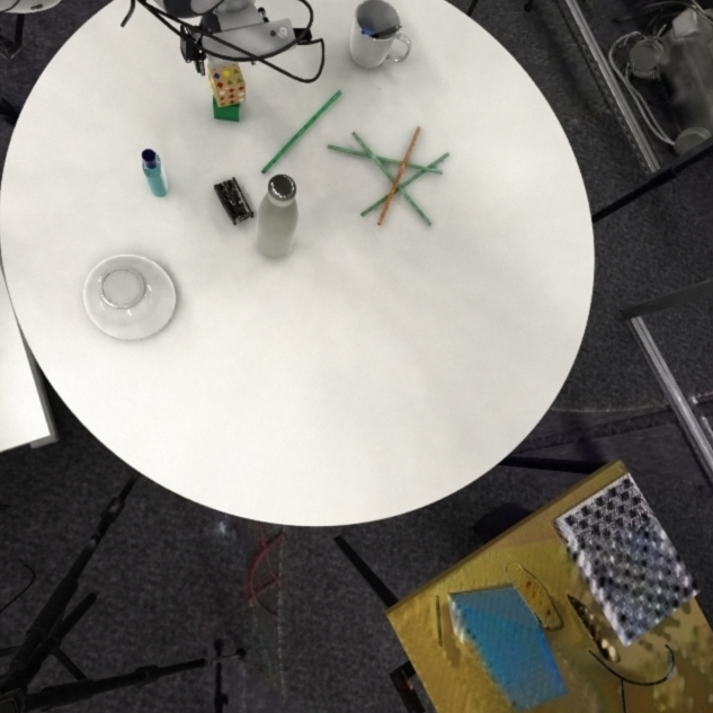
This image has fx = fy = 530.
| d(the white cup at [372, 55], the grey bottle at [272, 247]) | 47.1 cm |
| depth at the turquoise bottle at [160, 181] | 94.5 cm |
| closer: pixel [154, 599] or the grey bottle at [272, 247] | the grey bottle at [272, 247] |
